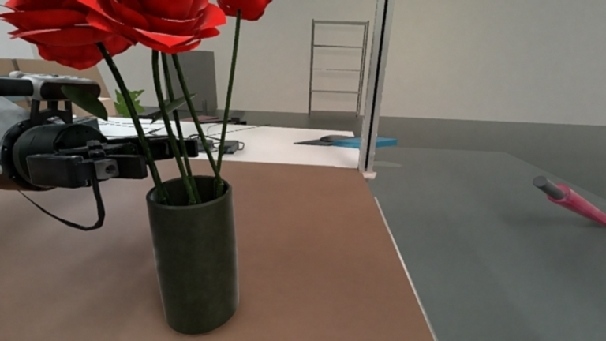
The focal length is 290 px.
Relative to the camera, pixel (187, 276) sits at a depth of 31 centimetres.
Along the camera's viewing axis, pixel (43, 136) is 31 centimetres out.
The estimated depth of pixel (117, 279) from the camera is 42 centimetres.
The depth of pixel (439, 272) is 157 centimetres.
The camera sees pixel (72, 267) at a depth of 45 centimetres.
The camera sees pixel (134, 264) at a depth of 46 centimetres.
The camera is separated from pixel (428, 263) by 164 centimetres.
